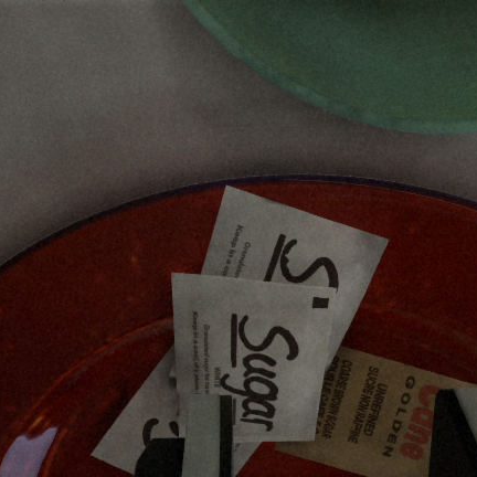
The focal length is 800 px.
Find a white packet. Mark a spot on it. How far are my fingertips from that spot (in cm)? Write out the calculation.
Where the fingertips would meet: at (337, 434), depth ≈ 12.2 cm
White packet: at (286, 341), depth ≈ 20.5 cm
Ahead = object depth - fingertip depth = 20.5 - 12.2 = 8.3 cm
Right of the fingertips ≈ -0.5 cm
Down from the fingertips ≈ -0.4 cm
Total distance = √(ahead² + right² + down²) = √(8.3² + (-0.5)² + (-0.4)²) = 8.3 cm
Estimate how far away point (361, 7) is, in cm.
17.4
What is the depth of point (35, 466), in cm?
24.1
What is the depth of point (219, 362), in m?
0.210
